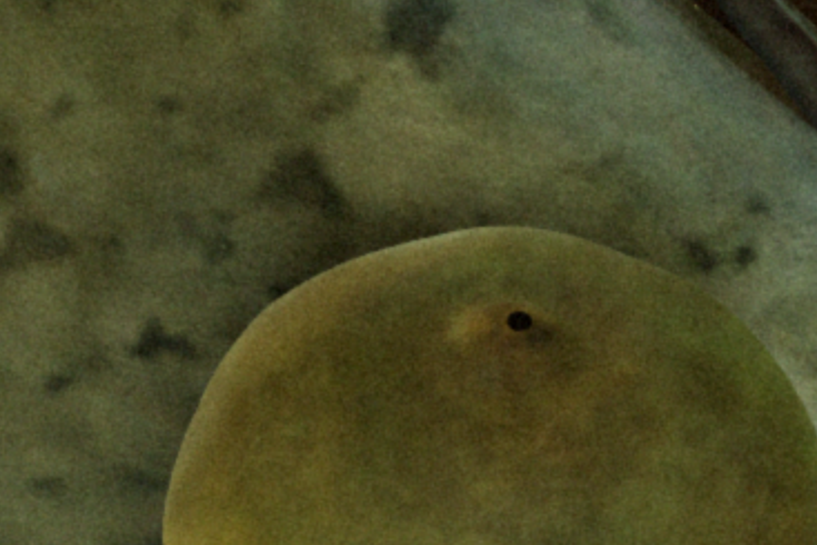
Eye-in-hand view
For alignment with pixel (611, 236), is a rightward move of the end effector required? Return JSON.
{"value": true}
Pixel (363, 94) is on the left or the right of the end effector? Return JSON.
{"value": "left"}
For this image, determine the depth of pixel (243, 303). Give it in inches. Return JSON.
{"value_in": 6.2}
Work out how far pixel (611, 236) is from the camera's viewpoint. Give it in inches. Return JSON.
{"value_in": 6.1}
